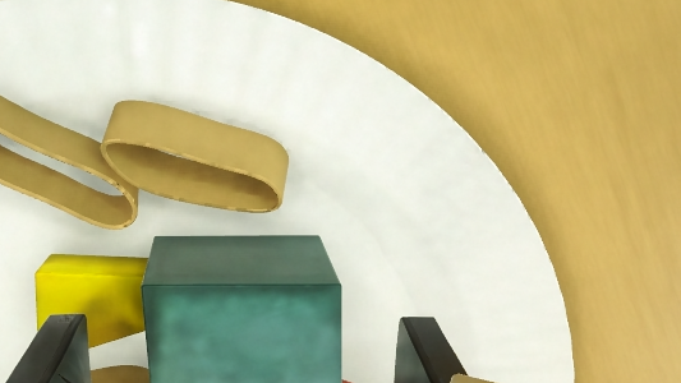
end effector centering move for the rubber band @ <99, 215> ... Left 3 cm and up 2 cm
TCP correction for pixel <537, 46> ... Right 7 cm and up 6 cm
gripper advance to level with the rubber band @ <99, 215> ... 3 cm
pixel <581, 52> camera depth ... 17 cm
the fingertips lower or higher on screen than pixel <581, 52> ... Lower
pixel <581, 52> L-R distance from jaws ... Right 8 cm
